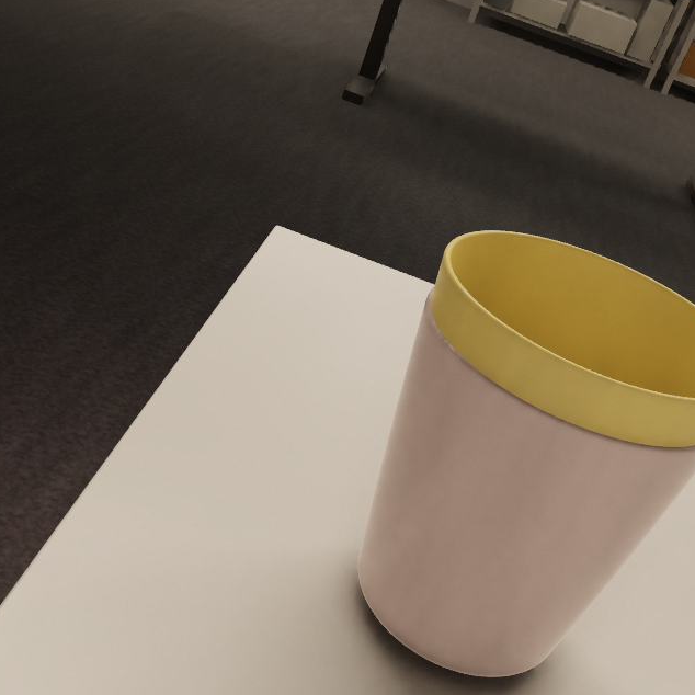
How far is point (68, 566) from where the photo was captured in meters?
0.257

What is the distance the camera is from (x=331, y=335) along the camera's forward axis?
40.9 centimetres

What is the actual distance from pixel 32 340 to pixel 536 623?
5.249ft

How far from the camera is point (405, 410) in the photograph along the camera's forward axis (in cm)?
25.3

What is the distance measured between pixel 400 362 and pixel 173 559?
0.159 metres

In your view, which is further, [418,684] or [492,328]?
[418,684]

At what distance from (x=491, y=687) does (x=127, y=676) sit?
3.65 inches

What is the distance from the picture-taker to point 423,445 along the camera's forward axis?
9.62 inches

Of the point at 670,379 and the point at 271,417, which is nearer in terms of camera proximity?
the point at 670,379

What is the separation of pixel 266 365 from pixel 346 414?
1.35 inches

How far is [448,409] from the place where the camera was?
0.235m

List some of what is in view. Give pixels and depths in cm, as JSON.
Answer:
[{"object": "yellow cup", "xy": [565, 316], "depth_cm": 28.6}, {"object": "pink cup", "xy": [467, 569], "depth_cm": 24.6}]

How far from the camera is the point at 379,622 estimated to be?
277mm

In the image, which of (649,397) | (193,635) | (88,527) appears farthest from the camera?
(88,527)

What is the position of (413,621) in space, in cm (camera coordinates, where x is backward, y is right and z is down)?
(-26.0, 1.6, 6.7)

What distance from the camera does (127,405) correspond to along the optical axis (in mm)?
1678

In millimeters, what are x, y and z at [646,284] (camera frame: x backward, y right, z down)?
(-277, 76, -16)

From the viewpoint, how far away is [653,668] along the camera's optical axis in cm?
29.7
